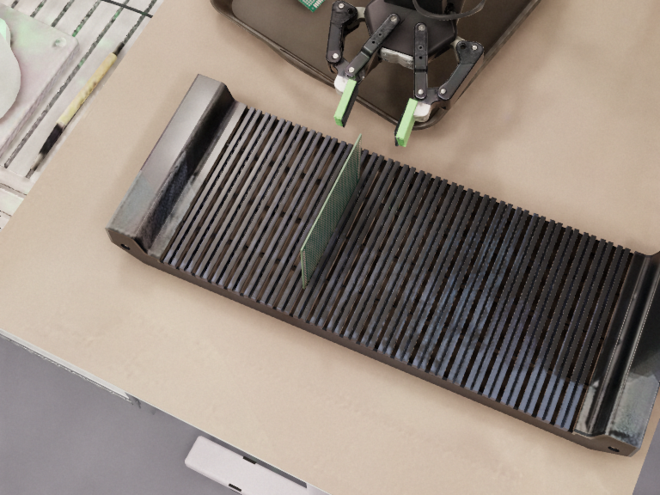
Where along the depth axis is the black slotted rack @ x=635, y=382, counting from the camera?
A: 1650 millimetres
B: 388 millimetres
C: 3404 millimetres
D: 800 millimetres

D

How far from the green circuit board @ x=312, y=257 is the pen @ x=105, y=65?
A: 273 millimetres
B: 744 millimetres
C: 165 millimetres
D: 451 millimetres

D

From the camera, how far is the green circuit board @ x=312, y=257?
A: 1362 millimetres
B: 845 millimetres

B

how far past the surface at x=326, y=412 is the surface at x=147, y=423, depth-wise
A: 900 millimetres
B: 1978 millimetres

A

Say which is more distant from the camera: the surface at x=596, y=192 or the pen @ x=105, y=65.
A: the pen @ x=105, y=65
B: the surface at x=596, y=192

A

